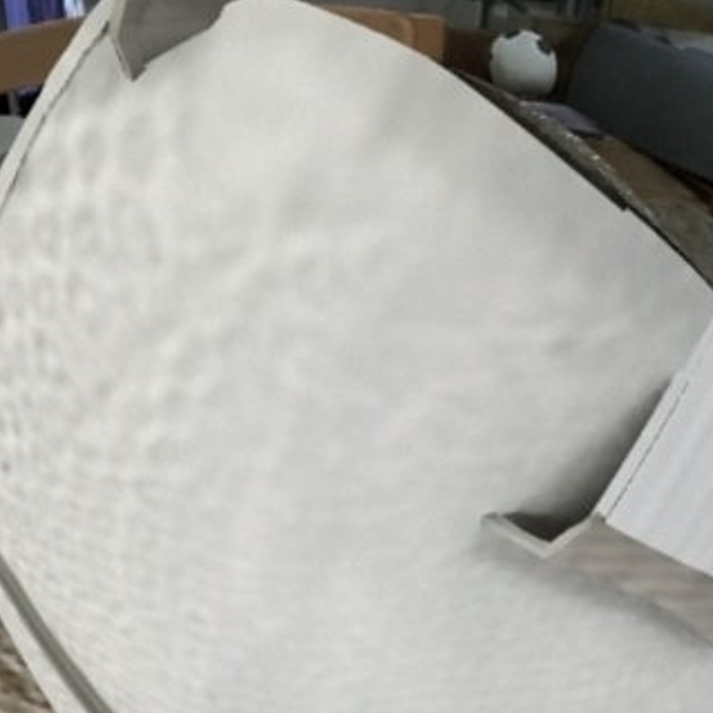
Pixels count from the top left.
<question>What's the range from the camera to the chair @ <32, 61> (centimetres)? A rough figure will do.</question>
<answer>54</answer>
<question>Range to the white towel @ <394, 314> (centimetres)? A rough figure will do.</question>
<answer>5</answer>
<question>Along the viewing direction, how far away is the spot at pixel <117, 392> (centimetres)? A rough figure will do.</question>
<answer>6</answer>
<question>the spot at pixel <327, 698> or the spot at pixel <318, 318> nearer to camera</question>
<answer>spot at pixel <318, 318></answer>
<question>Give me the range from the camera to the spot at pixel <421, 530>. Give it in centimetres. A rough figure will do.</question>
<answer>7</answer>
